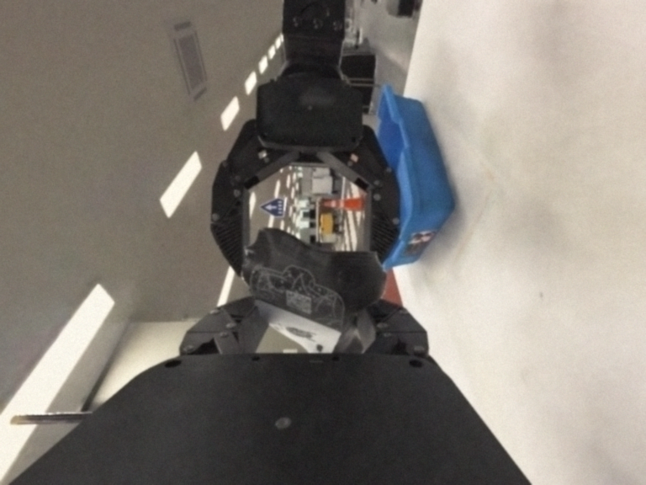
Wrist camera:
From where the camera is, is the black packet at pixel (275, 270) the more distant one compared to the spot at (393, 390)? yes
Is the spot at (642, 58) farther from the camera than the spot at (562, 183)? no
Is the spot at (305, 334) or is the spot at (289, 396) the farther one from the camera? the spot at (305, 334)
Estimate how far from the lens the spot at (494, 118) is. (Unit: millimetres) ~323mm
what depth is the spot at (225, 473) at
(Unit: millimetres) ~42mm
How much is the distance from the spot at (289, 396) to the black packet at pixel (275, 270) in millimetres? ~85mm
